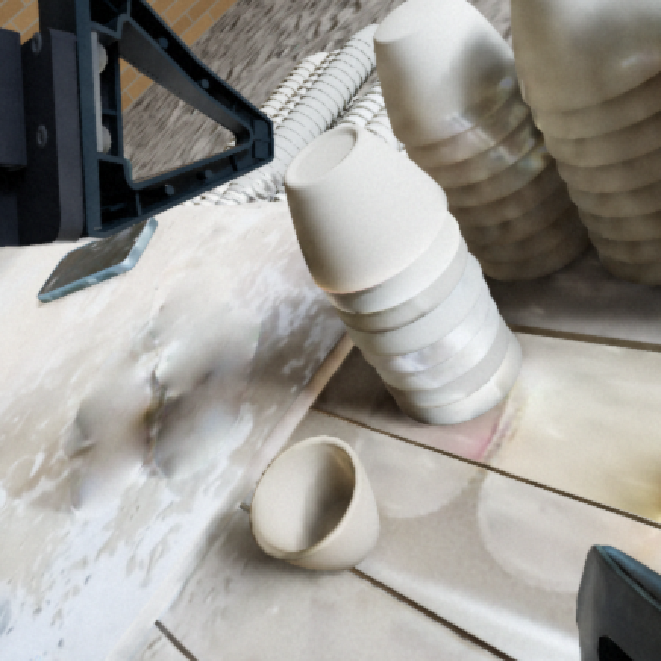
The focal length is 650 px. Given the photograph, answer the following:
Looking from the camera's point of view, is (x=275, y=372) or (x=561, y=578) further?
(x=275, y=372)

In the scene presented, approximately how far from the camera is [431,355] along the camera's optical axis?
0.300m

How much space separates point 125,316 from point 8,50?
468 millimetres

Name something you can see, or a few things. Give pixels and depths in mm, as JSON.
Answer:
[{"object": "smartphone", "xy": [117, 256], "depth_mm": 665}, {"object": "clay cup", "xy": [322, 510], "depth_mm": 328}]

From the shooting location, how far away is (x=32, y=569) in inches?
16.29

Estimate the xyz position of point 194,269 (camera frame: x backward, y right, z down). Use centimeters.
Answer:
(-57.4, -12.4, -5.6)

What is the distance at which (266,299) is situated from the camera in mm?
475

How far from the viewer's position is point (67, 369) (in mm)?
583

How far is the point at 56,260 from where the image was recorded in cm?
81.7

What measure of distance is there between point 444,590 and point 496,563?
2.4 centimetres

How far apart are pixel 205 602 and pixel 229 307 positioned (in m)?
0.225

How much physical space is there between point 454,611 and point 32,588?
0.276m

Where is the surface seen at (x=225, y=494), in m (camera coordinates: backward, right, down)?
(-0.364, -0.060, 0.092)

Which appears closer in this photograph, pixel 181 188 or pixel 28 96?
pixel 28 96

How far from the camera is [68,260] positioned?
2.457ft

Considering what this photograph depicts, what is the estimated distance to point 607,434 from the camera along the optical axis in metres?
0.286

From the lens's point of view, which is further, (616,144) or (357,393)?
(357,393)

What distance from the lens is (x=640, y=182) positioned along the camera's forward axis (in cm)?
27.9
